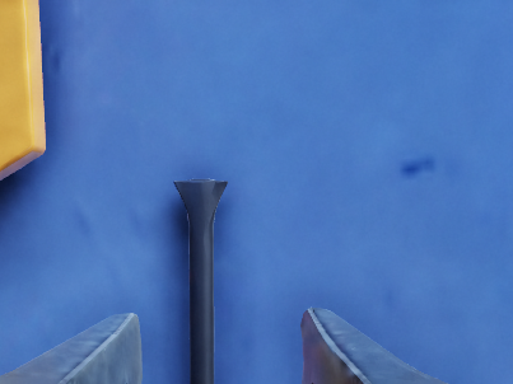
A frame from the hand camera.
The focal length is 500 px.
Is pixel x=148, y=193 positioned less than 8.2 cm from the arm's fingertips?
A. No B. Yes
B
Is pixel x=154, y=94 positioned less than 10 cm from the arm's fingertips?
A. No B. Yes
B
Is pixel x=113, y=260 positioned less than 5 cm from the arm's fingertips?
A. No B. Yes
B
